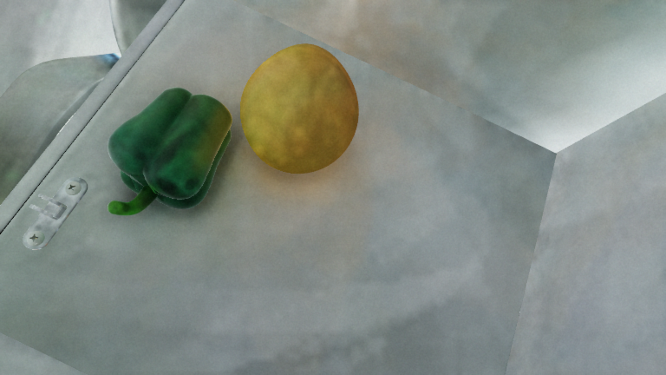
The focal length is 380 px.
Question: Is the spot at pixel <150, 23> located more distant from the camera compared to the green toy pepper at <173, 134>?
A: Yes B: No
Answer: A: Yes

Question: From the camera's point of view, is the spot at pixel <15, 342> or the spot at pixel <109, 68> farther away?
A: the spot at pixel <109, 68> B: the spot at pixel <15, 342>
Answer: A: the spot at pixel <109, 68>

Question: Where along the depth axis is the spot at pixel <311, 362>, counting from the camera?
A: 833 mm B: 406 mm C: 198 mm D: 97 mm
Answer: C: 198 mm

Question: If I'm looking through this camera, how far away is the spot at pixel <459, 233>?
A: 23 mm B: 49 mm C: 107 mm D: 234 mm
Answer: D: 234 mm

